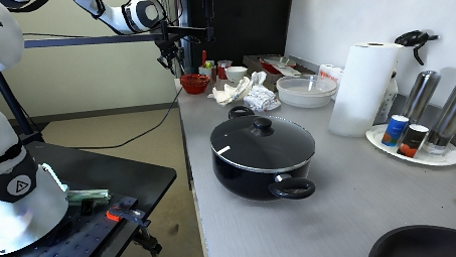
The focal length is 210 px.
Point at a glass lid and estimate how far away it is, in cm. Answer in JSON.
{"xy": [256, 145], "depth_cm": 45.9}
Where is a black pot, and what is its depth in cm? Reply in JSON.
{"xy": [259, 184], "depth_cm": 43.7}
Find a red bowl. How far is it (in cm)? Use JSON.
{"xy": [192, 78], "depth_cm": 117.5}
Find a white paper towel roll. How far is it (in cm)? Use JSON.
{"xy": [352, 108], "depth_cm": 68.0}
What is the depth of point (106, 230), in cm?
44.9
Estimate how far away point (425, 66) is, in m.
0.71
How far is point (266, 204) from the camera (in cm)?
48.6
